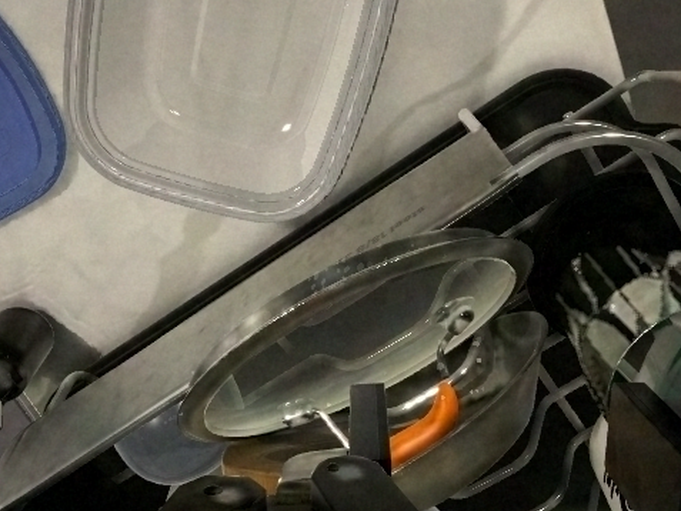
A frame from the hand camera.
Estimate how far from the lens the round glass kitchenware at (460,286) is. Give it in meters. Roughly 0.261 m.
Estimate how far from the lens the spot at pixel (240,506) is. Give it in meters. Roughly 0.108 m.
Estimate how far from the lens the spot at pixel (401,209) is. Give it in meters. Roughly 0.291 m.
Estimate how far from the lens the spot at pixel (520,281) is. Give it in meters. Roughly 0.302 m.
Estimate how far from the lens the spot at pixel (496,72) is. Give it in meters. Roughly 0.367 m.
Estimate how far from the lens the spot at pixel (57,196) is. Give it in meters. Roughly 0.391 m.
